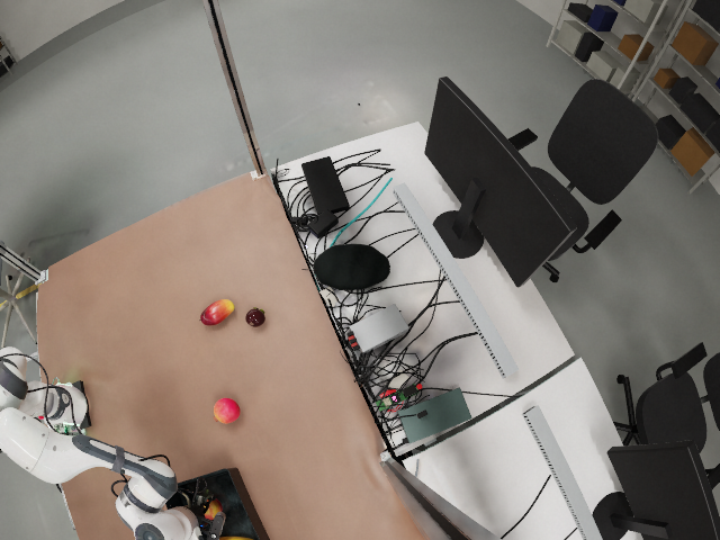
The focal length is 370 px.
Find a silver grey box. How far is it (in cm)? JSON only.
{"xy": [369, 327], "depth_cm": 111.6}
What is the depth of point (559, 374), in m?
1.083
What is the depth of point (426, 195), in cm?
138.1
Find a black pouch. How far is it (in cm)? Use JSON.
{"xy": [357, 270], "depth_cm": 119.5}
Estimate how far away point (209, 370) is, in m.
1.080
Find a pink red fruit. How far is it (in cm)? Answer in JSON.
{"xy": [226, 413], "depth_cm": 95.9}
